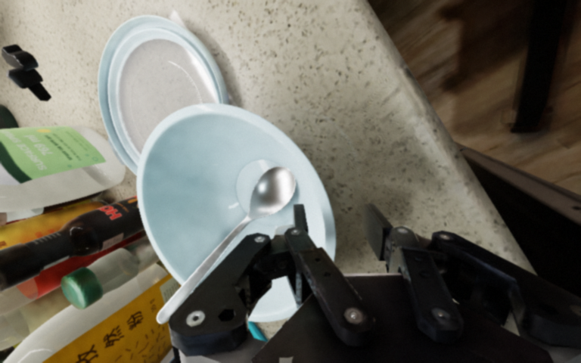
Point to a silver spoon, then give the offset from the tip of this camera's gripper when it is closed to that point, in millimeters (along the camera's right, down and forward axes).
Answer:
(264, 200), offset (-57, -4, 79)

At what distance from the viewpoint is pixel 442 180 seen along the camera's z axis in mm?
196

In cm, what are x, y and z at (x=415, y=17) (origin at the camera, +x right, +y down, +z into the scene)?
(45.1, -59.0, 85.0)

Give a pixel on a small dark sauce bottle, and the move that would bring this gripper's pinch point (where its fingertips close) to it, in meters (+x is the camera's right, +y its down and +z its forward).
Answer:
(76, 234), offset (-0.248, 0.030, 0.070)

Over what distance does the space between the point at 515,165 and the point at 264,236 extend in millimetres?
1117

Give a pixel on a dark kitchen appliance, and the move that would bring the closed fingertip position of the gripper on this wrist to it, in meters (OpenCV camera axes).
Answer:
[566,202], offset (0.303, 0.001, 0.115)

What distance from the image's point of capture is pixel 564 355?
7.0cm

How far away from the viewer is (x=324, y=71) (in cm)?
20.7

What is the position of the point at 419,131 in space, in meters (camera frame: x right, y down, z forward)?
(0.105, -0.041, 0.192)

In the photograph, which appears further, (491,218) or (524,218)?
(524,218)

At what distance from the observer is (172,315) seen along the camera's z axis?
7.4 centimetres

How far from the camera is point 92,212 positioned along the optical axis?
0.864 ft

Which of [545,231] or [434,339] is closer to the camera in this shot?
[434,339]

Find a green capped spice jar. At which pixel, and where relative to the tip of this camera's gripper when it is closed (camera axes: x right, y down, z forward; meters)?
(125, 259), offset (-0.228, 0.069, 0.113)

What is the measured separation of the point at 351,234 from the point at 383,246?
4.22 inches

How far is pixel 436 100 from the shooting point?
895 mm

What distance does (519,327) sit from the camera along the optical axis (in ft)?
0.26

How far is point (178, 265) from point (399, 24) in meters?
1.05

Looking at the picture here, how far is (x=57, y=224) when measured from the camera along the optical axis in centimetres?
30.9

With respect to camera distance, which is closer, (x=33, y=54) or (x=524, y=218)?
(x=524, y=218)

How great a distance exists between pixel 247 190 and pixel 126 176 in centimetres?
20.4
